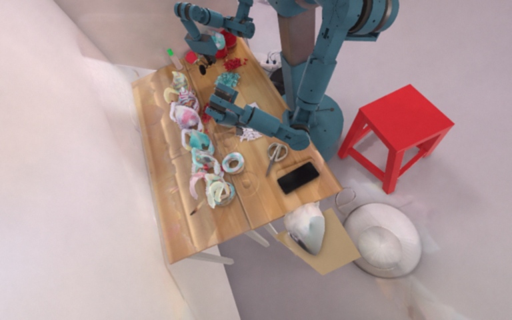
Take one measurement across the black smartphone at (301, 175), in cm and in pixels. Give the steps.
Actual span ≈ 16.7 cm
Endpoints: (280, 187), (315, 168)
Span in pixels = sqrt((315 - 280)^2 + (187 - 168)^2) = 40 px
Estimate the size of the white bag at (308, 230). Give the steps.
Actual span ≈ 17.2 cm
Endpoints: (297, 208), (318, 251)
Span in pixels = sqrt((318 - 297)^2 + (251 - 208)^2) = 48 px
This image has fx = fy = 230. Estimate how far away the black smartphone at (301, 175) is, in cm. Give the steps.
Depth = focal length * actual span / span in pixels = 230 * 16.7 / 40 = 96.0 cm
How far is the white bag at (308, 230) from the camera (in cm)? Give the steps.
Depth = focal length * actual span / span in pixels = 230 * 17.2 / 48 = 82.4 cm
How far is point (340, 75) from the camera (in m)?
2.101
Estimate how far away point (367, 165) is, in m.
1.569
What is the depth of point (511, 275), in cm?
125.7
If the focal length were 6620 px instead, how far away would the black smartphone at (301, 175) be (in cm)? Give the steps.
Depth = focal length * actual span / span in pixels = 6620 * 16.7 / 40 = 2763.8 cm
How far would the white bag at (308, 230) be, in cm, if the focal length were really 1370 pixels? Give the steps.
Depth = focal length * actual span / span in pixels = 1370 * 17.2 / 48 = 490.9 cm
